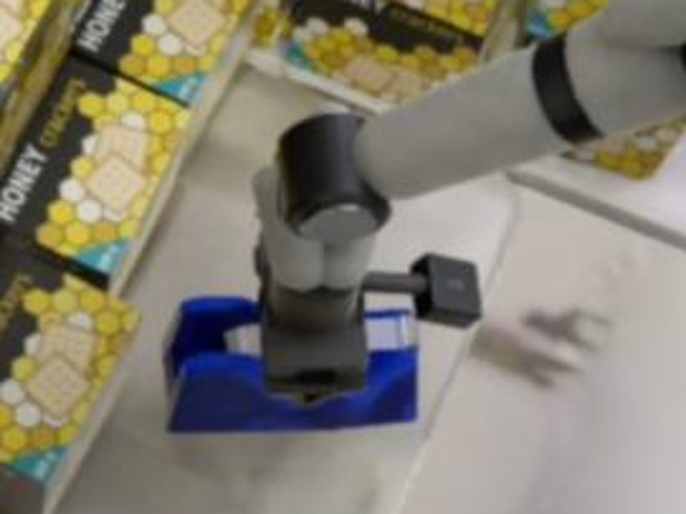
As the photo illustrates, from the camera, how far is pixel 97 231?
1530mm

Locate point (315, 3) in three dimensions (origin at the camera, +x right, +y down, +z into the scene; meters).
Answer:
(-0.021, -0.192, 1.684)

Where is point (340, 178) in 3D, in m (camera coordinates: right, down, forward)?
(-0.002, -0.045, 1.275)

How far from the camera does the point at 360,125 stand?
1.29 metres

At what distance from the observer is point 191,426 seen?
1530mm

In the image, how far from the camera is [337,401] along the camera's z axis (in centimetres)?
152.4

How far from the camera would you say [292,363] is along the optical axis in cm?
141.9

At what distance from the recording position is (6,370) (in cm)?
147.4

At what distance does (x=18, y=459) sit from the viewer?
4.754 ft

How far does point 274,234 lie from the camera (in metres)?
1.37

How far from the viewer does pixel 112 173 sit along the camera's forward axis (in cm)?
154.9
